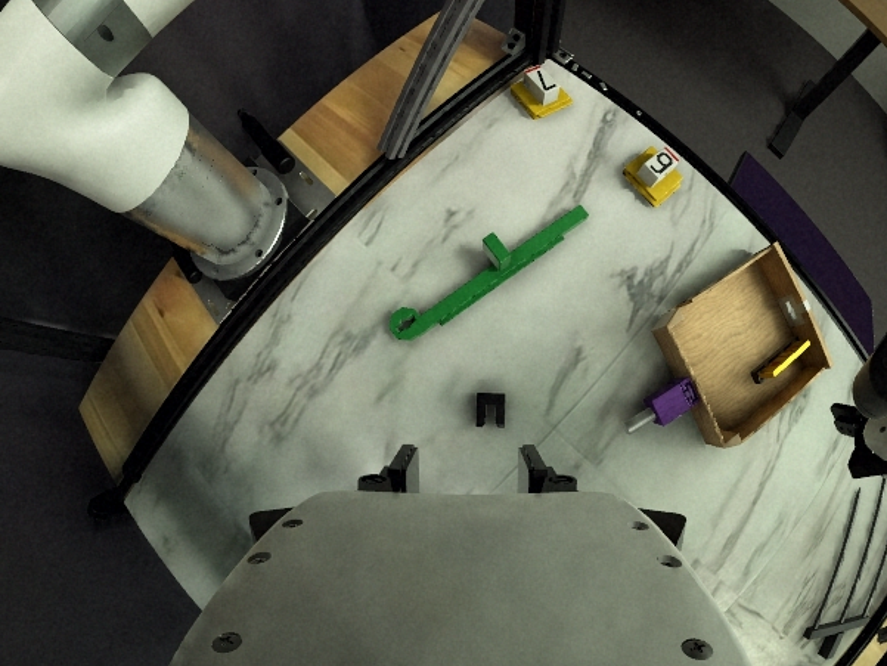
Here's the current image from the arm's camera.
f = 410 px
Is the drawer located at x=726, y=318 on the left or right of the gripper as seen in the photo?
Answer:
right
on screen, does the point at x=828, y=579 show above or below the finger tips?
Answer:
below
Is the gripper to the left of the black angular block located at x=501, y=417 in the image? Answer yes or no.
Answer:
yes
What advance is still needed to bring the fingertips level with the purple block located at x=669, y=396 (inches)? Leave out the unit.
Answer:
5
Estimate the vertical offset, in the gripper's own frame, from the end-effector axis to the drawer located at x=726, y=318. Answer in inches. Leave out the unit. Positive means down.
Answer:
-3
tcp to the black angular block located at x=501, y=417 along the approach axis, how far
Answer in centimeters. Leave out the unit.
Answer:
14
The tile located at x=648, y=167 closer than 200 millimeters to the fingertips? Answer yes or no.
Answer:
no
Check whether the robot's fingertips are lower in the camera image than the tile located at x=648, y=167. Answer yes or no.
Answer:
yes
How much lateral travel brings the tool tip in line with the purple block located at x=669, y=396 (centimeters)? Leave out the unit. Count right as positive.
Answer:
+17
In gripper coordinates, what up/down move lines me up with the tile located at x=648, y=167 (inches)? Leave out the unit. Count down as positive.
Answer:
-9
